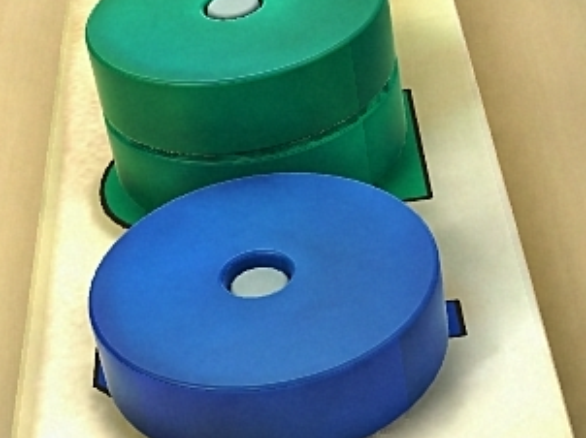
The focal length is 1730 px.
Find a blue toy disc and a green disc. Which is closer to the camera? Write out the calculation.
Blue toy disc: pixel (356, 349), depth ≈ 16.8 cm
Green disc: pixel (158, 53), depth ≈ 20.5 cm
Compare the depths: 16.8 < 20.5
Closer: blue toy disc
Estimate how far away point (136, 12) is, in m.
0.214
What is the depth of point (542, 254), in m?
0.210
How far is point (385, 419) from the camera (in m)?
0.172
